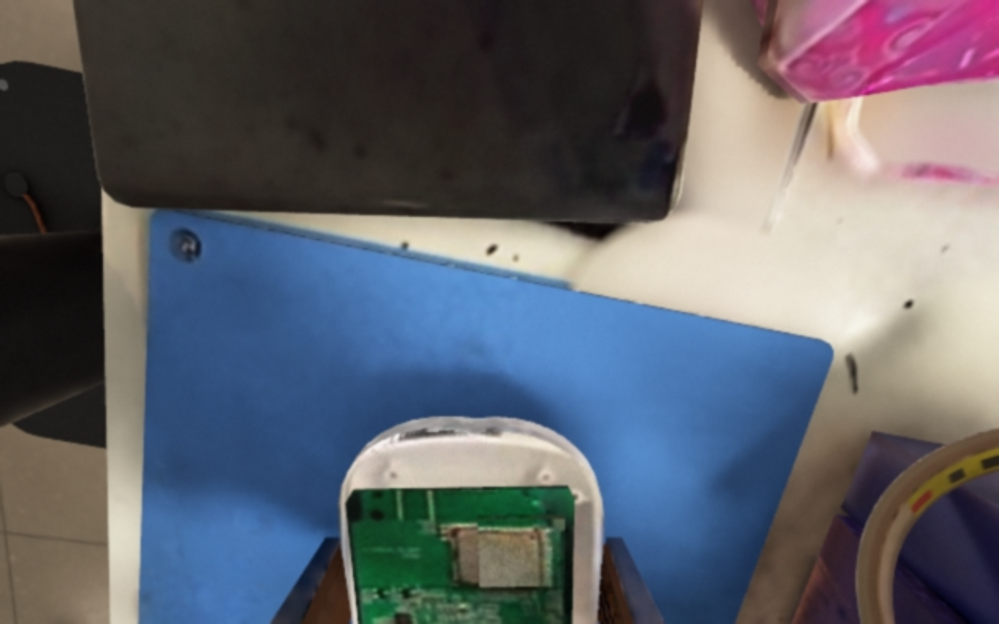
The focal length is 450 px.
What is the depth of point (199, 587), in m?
0.152
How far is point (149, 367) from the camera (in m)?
0.135
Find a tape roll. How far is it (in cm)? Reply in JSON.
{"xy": [882, 557], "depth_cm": 10.6}
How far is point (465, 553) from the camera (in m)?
0.112
